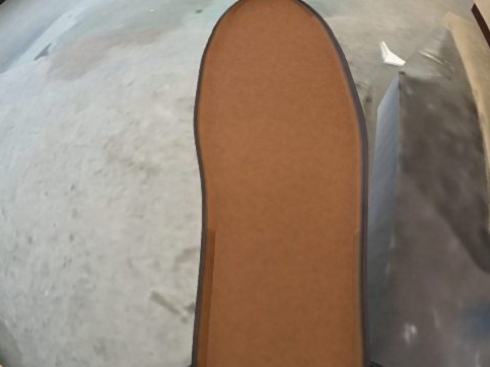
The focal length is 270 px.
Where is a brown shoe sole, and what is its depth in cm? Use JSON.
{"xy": [277, 322], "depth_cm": 8.3}
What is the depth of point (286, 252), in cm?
9.4
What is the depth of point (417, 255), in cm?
15.0
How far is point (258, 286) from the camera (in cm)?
8.8
